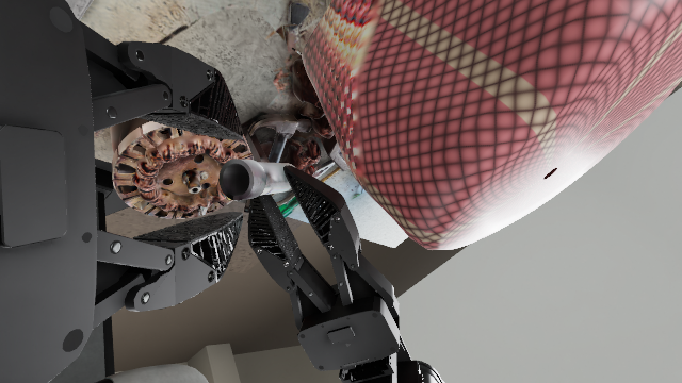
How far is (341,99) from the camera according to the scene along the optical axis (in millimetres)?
255

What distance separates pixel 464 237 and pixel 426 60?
13.4cm

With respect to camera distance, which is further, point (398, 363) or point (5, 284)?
point (398, 363)

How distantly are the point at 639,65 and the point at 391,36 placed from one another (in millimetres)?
142

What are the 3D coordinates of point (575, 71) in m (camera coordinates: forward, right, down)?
(0.150, 0.114, -0.058)

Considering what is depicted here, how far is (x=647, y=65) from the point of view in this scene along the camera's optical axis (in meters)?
0.167

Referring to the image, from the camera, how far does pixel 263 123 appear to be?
44.7 centimetres

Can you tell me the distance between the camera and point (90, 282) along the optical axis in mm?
70

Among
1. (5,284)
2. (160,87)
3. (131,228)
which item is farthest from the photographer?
(131,228)

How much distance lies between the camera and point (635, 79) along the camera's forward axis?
0.564 ft

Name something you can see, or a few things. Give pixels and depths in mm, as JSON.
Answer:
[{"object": "grey pipe fitting", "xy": [263, 180], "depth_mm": 212}]

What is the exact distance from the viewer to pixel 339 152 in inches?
21.67

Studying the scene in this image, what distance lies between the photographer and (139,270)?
113mm

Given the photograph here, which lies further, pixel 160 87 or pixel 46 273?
pixel 160 87

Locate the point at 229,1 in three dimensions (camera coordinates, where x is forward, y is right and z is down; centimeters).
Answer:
(33.8, -12.2, -20.8)

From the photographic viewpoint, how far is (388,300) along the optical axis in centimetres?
25.7

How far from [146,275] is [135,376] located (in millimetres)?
450

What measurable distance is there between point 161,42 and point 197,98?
270 mm
